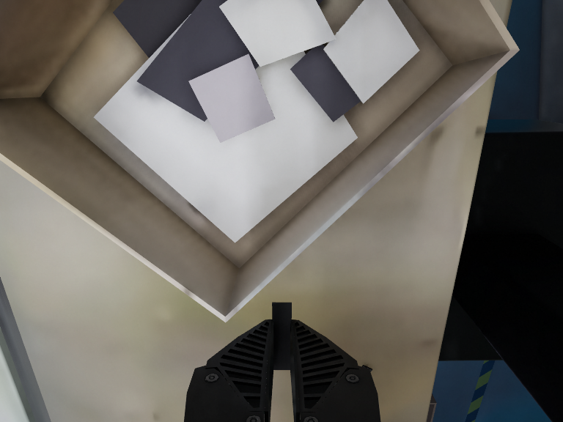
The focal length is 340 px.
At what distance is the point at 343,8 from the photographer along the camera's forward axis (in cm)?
19.8

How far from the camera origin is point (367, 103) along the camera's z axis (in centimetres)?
21.7

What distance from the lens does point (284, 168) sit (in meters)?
0.226

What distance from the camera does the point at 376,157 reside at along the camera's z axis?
19.1 centimetres

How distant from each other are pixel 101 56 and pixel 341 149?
0.160m

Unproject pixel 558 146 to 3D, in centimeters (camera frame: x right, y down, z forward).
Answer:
(54.0, -12.6, 65.6)

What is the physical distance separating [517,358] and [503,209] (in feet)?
0.984

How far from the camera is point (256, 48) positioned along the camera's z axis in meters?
0.187

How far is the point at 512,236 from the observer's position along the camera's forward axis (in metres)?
0.715

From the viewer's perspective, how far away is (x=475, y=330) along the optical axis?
81.9 cm

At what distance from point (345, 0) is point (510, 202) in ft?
2.213

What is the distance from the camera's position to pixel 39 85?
205mm

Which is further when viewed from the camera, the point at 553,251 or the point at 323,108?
the point at 553,251

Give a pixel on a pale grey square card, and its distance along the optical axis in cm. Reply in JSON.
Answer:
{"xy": [222, 102], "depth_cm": 20.1}

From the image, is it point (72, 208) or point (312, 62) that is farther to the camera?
point (312, 62)

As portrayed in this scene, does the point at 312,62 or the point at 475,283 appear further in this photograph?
the point at 475,283

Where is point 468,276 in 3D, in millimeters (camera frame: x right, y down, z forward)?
(383, 134, 689)

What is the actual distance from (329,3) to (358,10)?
0.95 inches
